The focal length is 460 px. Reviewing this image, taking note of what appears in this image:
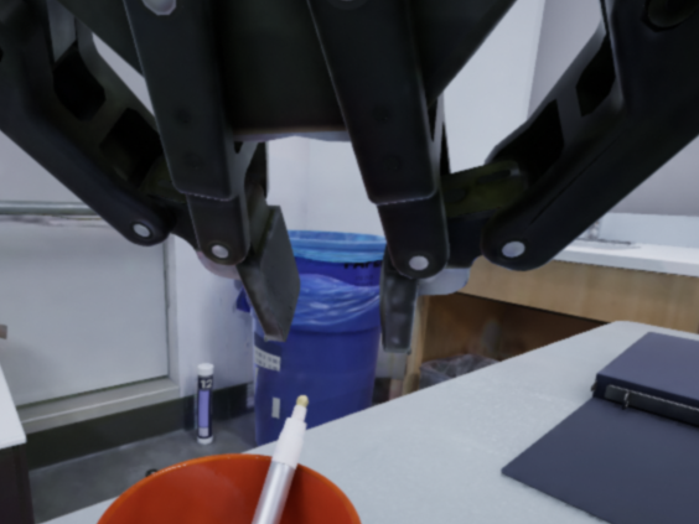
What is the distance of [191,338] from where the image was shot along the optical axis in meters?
1.810

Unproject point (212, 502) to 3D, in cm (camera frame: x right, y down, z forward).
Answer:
(-5.9, 10.4, 18.0)

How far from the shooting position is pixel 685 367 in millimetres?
623

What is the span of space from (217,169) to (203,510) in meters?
0.159

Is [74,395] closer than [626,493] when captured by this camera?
No

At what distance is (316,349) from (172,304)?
65.5 centimetres

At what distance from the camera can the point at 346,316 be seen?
1541mm

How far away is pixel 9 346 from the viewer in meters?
1.440

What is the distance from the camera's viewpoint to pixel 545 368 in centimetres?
70.5

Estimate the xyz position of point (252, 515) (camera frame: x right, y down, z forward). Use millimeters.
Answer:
(-43, 111, 184)

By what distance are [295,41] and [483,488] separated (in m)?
0.397

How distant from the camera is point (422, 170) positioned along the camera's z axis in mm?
79

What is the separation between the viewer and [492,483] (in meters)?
0.386

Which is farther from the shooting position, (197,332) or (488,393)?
(197,332)

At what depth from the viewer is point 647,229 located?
177.3 cm

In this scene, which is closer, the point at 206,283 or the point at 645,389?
the point at 645,389

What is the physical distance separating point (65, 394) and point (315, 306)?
3.318ft
